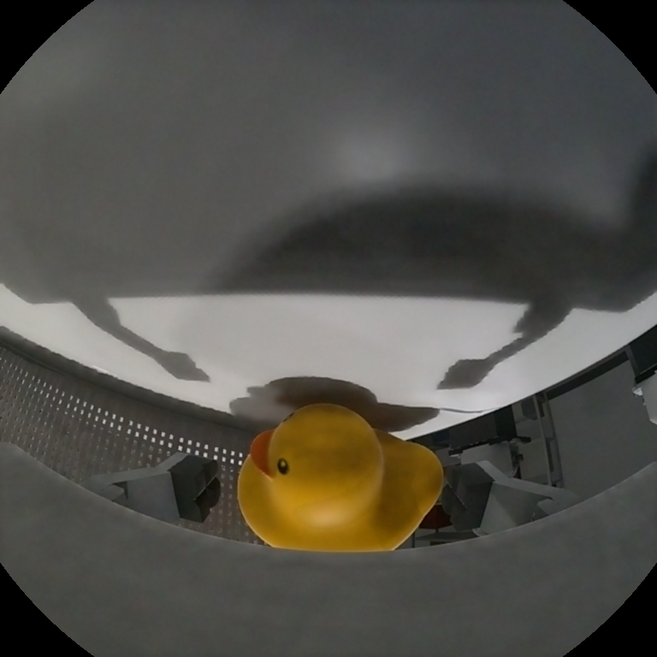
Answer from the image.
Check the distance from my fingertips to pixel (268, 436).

2.9cm.

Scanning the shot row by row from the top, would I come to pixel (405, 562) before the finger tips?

No.

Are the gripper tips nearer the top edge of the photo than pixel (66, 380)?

No.

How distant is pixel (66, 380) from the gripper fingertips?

15.6cm.

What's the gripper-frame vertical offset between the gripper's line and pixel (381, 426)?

0.5cm up.

